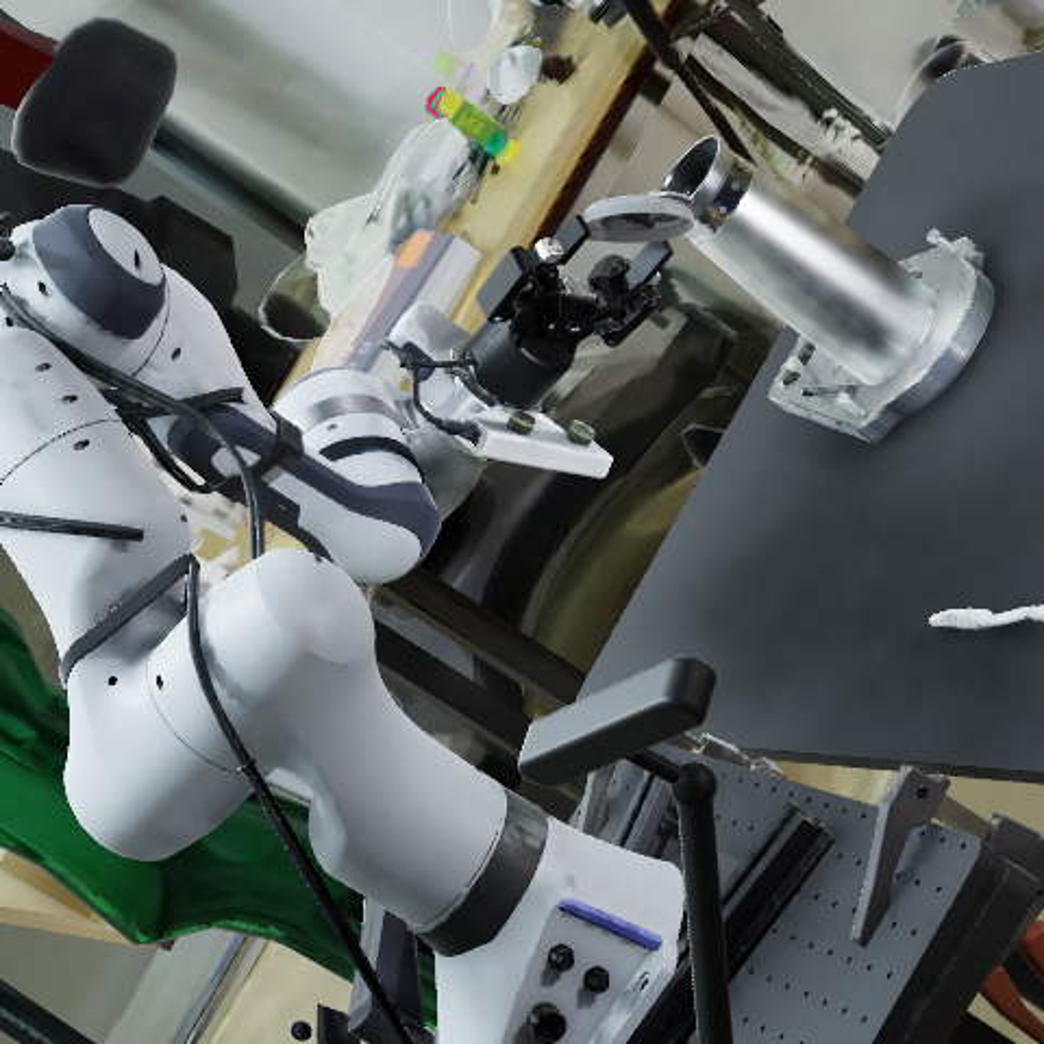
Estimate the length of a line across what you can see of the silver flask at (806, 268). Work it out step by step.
Actual size ~ 24.7 cm
Opposite edges: (672, 167), (917, 351)
Apparent size = sqrt((917 - 672)**2 + (351 - 167)**2) = 306 px
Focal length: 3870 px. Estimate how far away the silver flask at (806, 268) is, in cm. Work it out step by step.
Depth = focal length * actual size / apparent size = 3870 * 24.7 / 306 = 312.4 cm
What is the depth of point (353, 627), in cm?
245.2
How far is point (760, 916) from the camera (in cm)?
256.0
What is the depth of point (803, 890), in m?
2.54
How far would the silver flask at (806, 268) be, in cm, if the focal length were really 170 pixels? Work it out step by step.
Depth = focal length * actual size / apparent size = 170 * 24.7 / 306 = 13.7 cm
